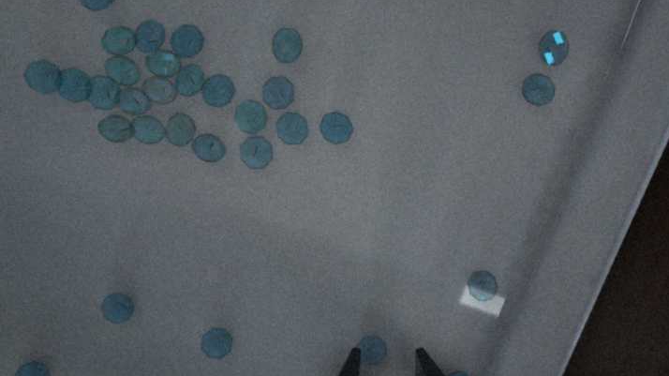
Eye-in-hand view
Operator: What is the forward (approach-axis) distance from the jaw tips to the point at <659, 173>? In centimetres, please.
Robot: About 0.9 cm.
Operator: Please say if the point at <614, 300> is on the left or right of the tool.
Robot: Right, as far as I can tell.
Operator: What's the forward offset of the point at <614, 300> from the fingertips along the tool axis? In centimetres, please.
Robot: 0.9 cm.
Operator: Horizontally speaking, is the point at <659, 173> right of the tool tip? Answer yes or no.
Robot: Yes.
